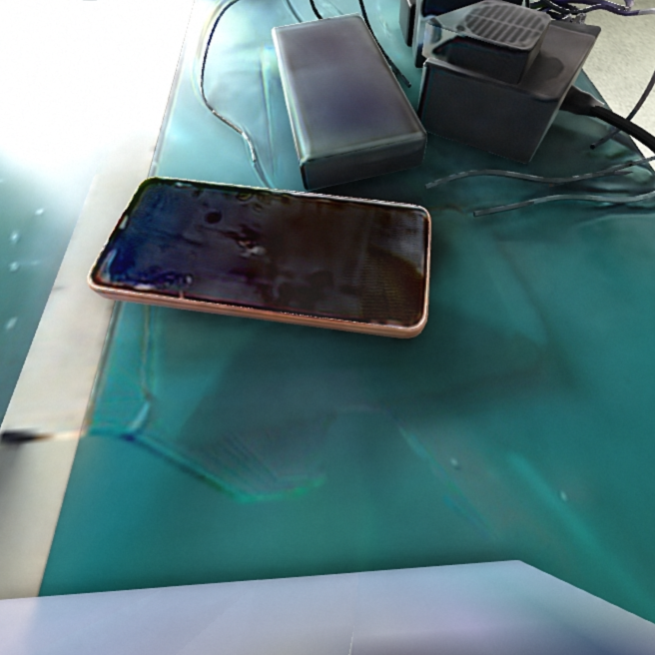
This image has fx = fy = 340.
- I'm trying to figure out if the black power supply seen at <488, 55> or the grey power adapter is closer to the camera. Which?
= black power supply
- Along its longest axis, how long is the phone in centimetres? Number only.
= 16.1
- Can you tell how far the thin cables seen at <633, 199> is from the camera in centimetres? Number only.
= 18.7
